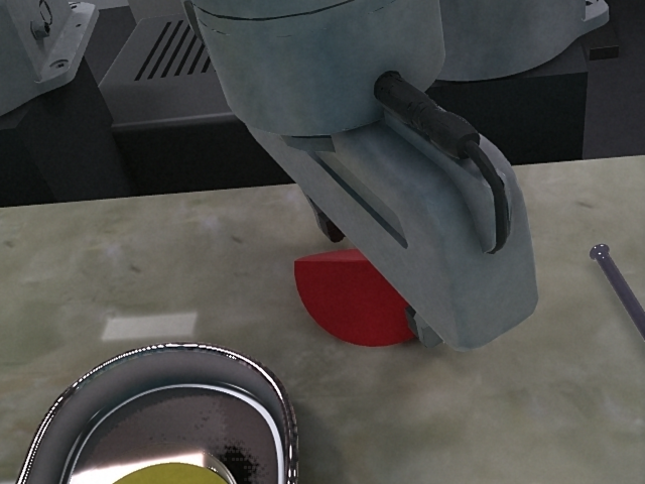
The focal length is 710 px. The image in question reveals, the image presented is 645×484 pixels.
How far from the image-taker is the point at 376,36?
229mm

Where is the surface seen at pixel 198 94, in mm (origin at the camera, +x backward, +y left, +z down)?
(-744, 131, -156)

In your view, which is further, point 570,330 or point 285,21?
point 570,330

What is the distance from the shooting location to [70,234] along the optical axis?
1.496ft

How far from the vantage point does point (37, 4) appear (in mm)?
634

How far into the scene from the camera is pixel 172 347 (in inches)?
13.25

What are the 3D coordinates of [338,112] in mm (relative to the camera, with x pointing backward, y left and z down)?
(-243, -5, -45)

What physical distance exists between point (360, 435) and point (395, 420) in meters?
0.017

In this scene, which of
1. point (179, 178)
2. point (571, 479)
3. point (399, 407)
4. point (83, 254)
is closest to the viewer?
point (571, 479)

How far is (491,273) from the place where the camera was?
23.5 centimetres

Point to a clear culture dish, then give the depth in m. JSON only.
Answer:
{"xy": [158, 455], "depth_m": 0.308}

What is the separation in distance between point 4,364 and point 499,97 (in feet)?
1.193

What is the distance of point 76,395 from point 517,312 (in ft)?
0.676

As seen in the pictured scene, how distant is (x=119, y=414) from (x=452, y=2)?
1.090 ft

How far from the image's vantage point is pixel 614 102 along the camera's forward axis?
164.9 cm

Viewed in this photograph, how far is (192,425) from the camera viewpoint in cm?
32.6

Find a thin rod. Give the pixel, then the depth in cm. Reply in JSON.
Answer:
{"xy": [605, 264], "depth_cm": 34.1}

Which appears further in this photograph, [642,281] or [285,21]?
[642,281]

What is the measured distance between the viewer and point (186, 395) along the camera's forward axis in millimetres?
339
